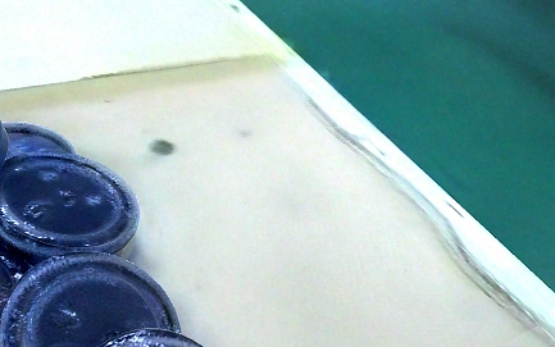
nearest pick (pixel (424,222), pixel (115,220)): pixel (115,220)
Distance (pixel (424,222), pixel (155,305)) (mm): 165
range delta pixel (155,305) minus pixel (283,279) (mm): -53
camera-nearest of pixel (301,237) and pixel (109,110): pixel (301,237)
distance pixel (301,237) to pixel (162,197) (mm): 73
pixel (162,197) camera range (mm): 291
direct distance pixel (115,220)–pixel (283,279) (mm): 82
